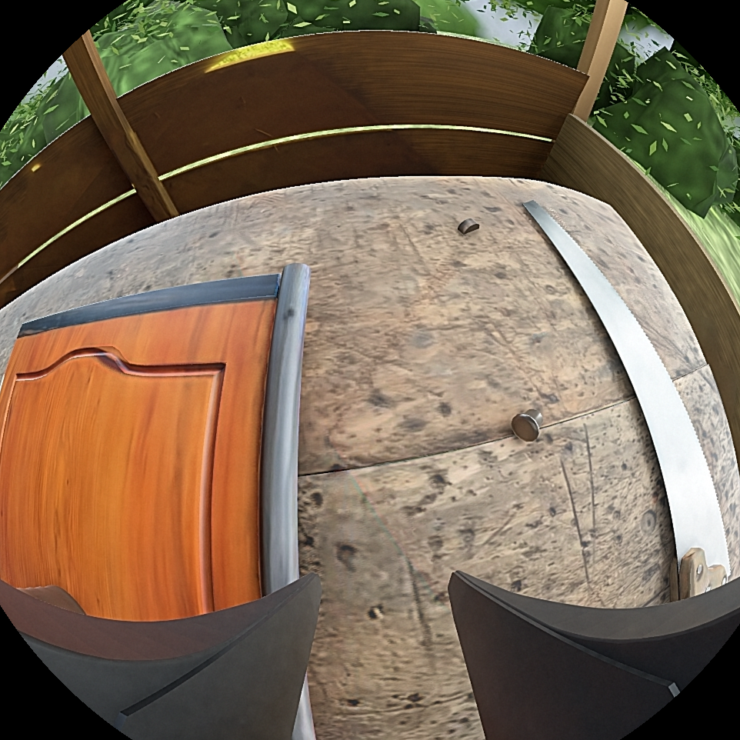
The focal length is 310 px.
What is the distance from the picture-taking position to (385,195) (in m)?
0.297

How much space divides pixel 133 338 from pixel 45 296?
12.13 inches

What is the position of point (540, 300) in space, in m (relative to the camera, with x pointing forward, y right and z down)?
(0.239, 0.151, -0.062)

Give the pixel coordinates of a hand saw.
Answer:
[621,325]

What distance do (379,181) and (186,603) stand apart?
0.427 m

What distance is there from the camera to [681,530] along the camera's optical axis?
13.5 cm

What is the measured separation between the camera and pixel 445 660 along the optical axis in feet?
0.423

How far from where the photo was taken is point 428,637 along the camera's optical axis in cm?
13.7

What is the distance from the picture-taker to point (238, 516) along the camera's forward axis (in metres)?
0.154

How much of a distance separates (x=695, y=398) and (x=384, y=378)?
342 millimetres

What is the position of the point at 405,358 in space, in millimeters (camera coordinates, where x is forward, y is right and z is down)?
(214, 25, -8)

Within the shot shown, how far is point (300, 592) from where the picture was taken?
6.4 centimetres

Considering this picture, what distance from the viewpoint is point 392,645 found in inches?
5.34

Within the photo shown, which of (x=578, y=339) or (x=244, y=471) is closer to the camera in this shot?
(x=244, y=471)

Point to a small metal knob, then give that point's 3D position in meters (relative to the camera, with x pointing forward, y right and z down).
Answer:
[521,421], at (0.180, 0.098, 0.034)

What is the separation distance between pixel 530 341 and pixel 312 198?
265 millimetres

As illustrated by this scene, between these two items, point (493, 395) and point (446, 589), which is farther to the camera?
point (493, 395)

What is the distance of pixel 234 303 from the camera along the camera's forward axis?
0.214 metres

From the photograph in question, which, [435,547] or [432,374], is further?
[432,374]
